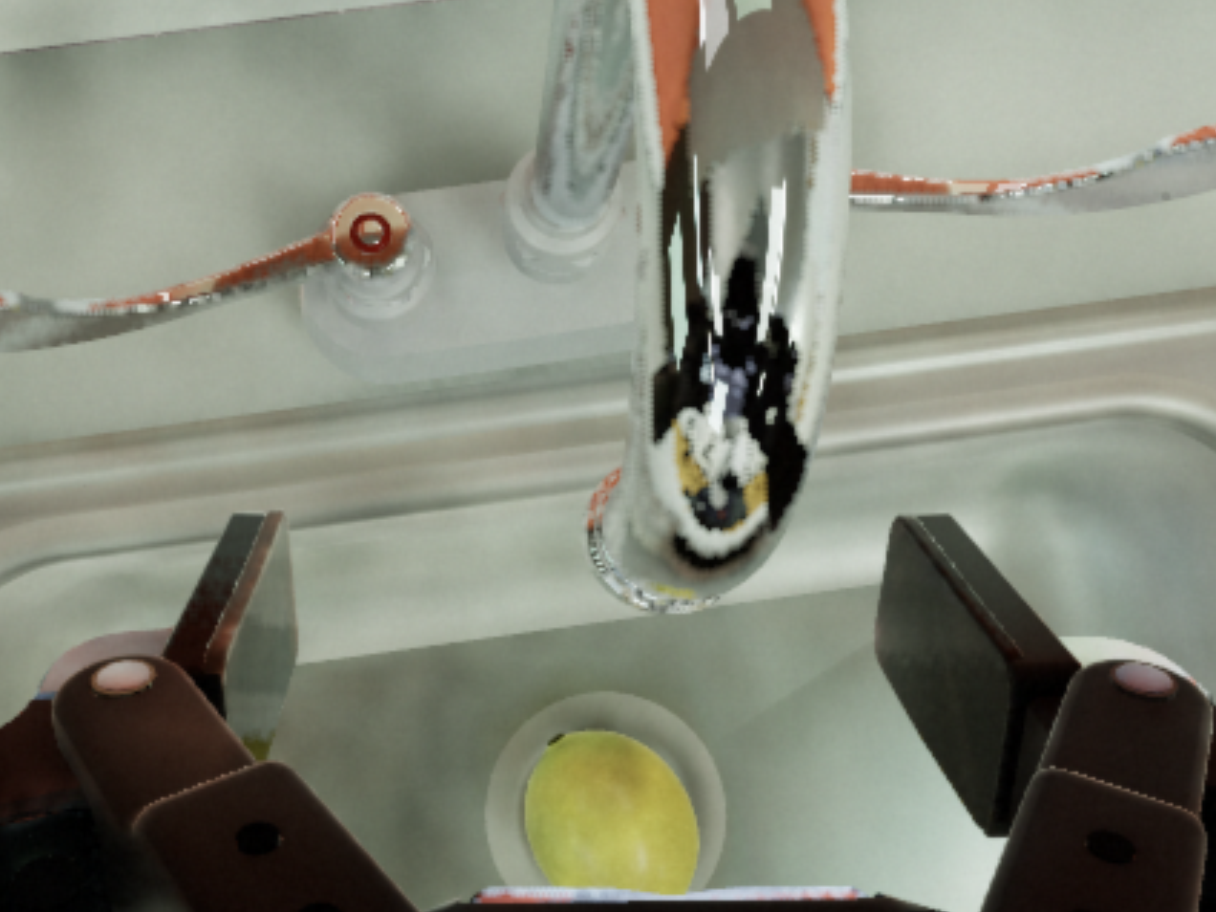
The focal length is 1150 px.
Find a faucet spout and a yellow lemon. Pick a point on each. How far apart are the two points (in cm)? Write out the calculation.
Faucet spout: pixel (744, 124), depth ~ 10.1 cm
Yellow lemon: pixel (606, 778), depth ~ 38.8 cm
Offset in the image plane ~ 14.1 cm
Depth offset = 38.8 - 10.1 = 28.7 cm
Straight-line distance = sqrt(offset in the image plane**2 + depth offset**2) = sqrt(14.1**2 + 28.7**2) = 32.0 cm
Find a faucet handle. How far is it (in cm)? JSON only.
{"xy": [1174, 156], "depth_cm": 25.0}
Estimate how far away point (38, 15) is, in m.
0.335
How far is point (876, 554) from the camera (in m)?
0.447
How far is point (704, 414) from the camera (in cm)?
11.2
